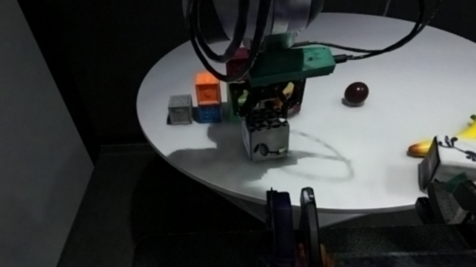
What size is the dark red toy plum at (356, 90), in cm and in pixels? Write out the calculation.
Physical size ≈ 5.1 cm
Edge pixels: (356, 82), (356, 104)
Size in the image = 104 - 82 = 22 px
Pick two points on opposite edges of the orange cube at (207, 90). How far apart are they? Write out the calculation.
Physical size ≈ 7.5 cm
Edge pixels: (207, 72), (208, 104)
Size in the image = √((208 - 207)² + (104 - 72)²) = 32 px
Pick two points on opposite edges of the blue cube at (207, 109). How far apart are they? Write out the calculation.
Physical size ≈ 5.7 cm
Edge pixels: (198, 110), (222, 109)
Size in the image = √((222 - 198)² + (110 - 109)²) = 24 px
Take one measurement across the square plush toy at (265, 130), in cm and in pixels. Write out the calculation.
Physical size ≈ 10.6 cm
Edge pixels: (262, 108), (269, 158)
Size in the image = √((269 - 262)² + (158 - 108)²) = 50 px
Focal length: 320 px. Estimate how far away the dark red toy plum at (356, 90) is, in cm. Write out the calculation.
Depth = focal length · physical size / size in the image = 320 · 5.1 / 22 = 74.2 cm
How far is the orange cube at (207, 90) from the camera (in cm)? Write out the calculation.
Depth = focal length · physical size / size in the image = 320 · 7.5 / 32 = 75.0 cm
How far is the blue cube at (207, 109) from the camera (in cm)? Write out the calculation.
Depth = focal length · physical size / size in the image = 320 · 5.7 / 24 = 76.0 cm
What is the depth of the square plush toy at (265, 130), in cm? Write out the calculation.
Depth = focal length · physical size / size in the image = 320 · 10.6 / 50 = 67.8 cm
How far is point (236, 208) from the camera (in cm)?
155.9
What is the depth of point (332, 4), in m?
1.346
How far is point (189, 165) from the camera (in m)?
0.707
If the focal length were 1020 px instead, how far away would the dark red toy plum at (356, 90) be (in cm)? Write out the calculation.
Depth = focal length · physical size / size in the image = 1020 · 5.1 / 22 = 236.5 cm
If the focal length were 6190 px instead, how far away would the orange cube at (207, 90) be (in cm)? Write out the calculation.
Depth = focal length · physical size / size in the image = 6190 · 7.5 / 32 = 1450.8 cm
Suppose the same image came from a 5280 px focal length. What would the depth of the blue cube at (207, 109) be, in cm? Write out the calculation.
Depth = focal length · physical size / size in the image = 5280 · 5.7 / 24 = 1254.0 cm
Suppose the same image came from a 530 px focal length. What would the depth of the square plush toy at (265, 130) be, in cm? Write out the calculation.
Depth = focal length · physical size / size in the image = 530 · 10.6 / 50 = 112.4 cm
